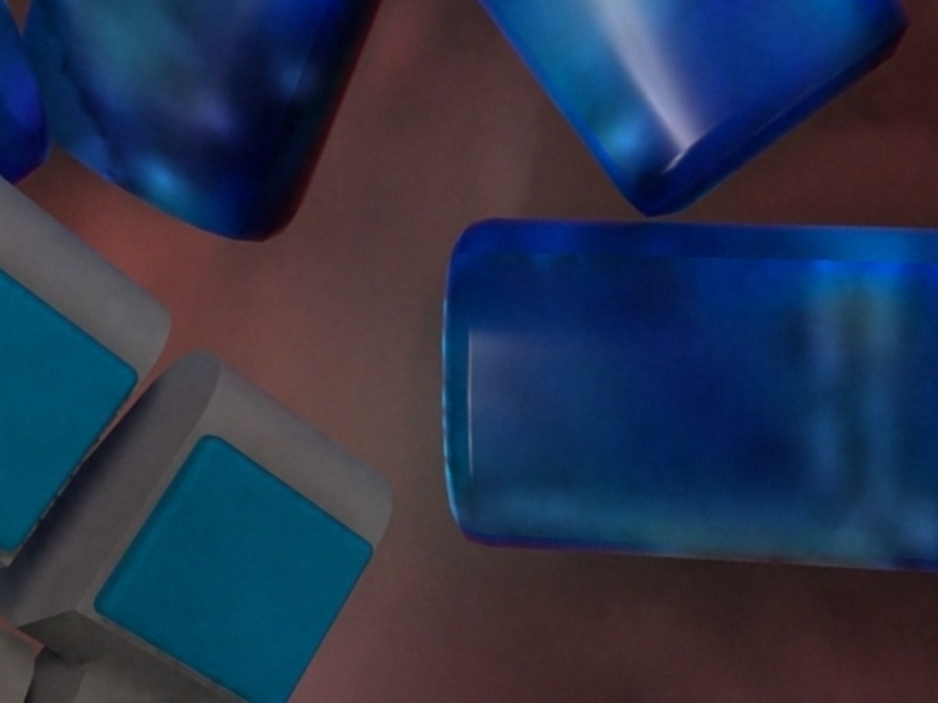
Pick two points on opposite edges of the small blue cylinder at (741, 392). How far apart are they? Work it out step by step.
Real size ≈ 3.6 cm
Endpoints: (737, 560), (746, 224)
Size in pixels = √((746 − 737)² + (560 − 224)²) = 336 px
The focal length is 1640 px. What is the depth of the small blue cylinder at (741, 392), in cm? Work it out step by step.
Distance = focal length × real size ÷ size in pixels = 1640 × 3.6 ÷ 336 = 17.6 cm
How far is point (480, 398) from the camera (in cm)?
17.3
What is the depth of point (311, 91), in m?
0.171
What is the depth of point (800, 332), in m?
0.167
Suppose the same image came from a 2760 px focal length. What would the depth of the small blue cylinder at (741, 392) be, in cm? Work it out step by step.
Distance = focal length × real size ÷ size in pixels = 2760 × 3.6 ÷ 336 = 29.6 cm
